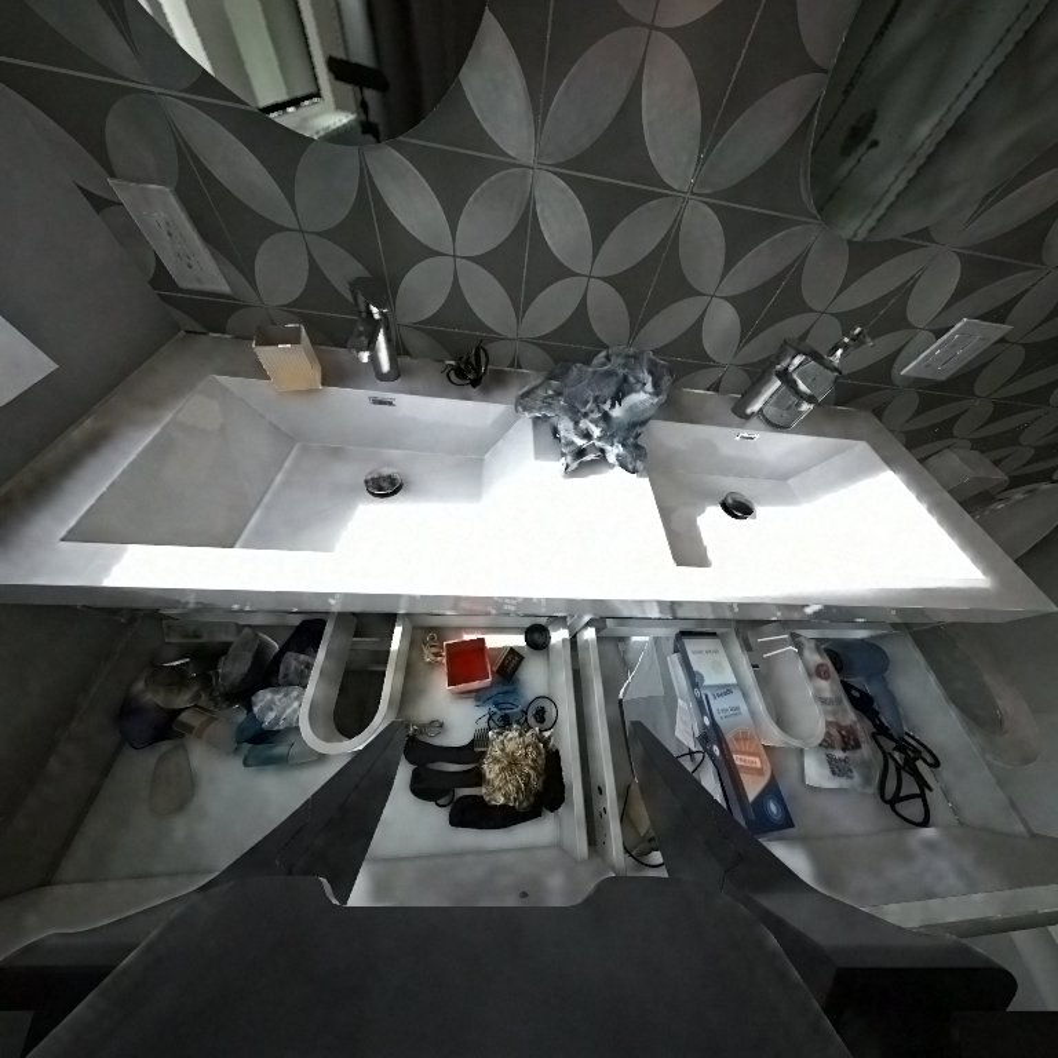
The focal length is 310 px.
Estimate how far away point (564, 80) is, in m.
0.37
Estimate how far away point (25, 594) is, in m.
0.35
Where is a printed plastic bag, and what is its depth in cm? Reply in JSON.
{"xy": [845, 725], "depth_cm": 55.5}
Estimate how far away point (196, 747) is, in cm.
47.1
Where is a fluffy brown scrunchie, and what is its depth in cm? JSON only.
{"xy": [517, 776], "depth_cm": 47.2}
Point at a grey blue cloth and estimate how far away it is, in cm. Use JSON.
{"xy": [616, 412], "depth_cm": 49.6}
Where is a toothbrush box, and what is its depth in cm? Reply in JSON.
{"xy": [729, 739], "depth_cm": 51.5}
